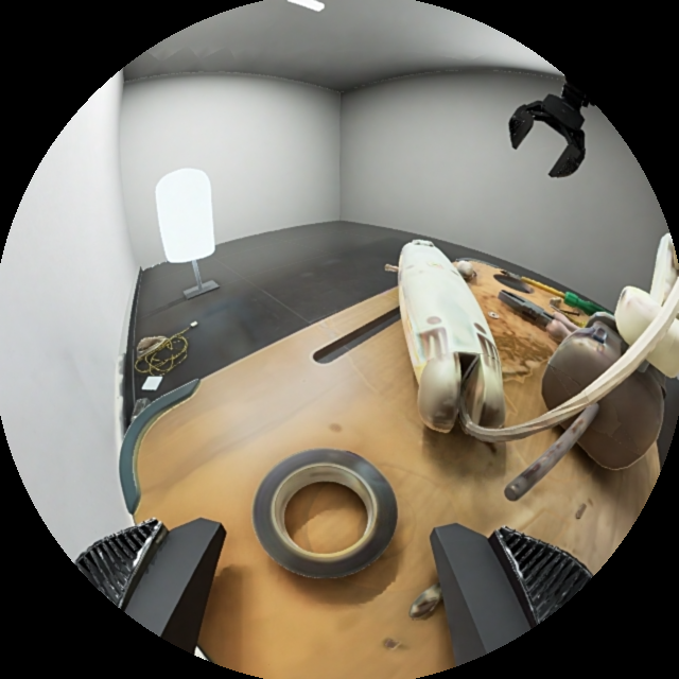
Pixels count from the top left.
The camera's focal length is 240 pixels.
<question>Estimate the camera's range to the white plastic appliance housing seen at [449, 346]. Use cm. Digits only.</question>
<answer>11.4</answer>
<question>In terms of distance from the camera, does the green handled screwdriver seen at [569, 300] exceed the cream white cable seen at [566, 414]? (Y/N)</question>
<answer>Y</answer>
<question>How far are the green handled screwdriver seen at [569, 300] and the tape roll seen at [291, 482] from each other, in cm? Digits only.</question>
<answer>46.4</answer>
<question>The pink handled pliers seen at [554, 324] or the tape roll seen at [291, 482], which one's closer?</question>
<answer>tape roll</answer>
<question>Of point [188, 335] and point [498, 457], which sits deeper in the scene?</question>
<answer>point [188, 335]</answer>
